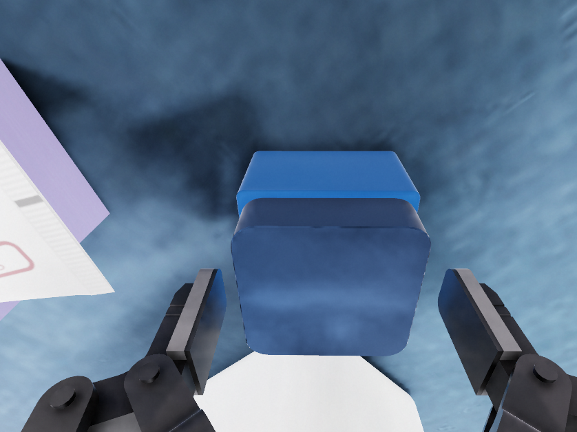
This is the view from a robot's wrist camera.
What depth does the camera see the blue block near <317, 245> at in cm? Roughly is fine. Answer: 10 centimetres
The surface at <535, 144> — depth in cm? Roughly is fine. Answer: 13 centimetres
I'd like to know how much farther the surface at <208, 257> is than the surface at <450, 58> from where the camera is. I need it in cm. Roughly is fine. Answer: 6 centimetres
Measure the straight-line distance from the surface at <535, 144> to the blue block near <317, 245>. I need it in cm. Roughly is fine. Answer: 11 centimetres
